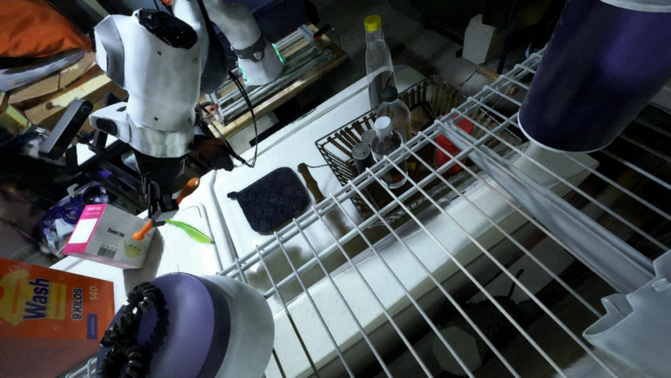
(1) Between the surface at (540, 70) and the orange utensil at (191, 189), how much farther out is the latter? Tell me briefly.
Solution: About 28.6 cm further away.
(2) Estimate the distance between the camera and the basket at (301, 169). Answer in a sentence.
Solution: I'd say 55.6 cm.
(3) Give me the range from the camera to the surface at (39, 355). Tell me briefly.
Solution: Close to 54.3 cm.
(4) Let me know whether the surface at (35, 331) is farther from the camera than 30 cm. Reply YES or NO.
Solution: YES.
